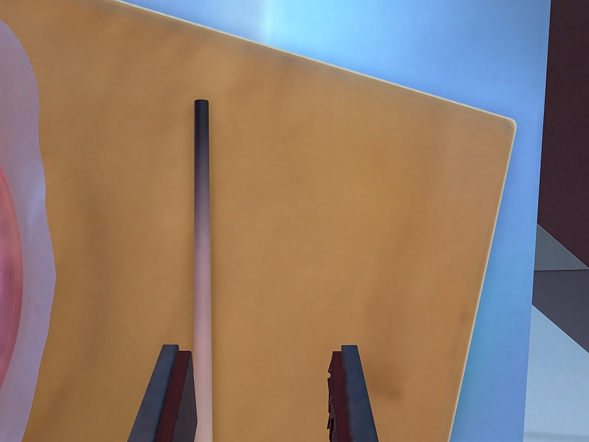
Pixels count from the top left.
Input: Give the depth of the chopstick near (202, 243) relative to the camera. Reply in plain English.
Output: The chopstick near (202, 243) sits 0.222 meters from the camera.
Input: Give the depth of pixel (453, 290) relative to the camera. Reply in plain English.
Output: Pixel (453, 290) sits 0.239 meters from the camera.
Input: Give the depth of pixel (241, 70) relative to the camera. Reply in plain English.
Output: Pixel (241, 70) sits 0.234 meters from the camera.
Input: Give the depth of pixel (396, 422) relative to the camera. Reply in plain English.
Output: Pixel (396, 422) sits 0.232 meters from the camera.
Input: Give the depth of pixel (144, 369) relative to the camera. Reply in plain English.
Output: Pixel (144, 369) sits 0.221 meters from the camera.
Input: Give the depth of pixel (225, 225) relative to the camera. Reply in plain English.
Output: Pixel (225, 225) sits 0.229 meters from the camera.
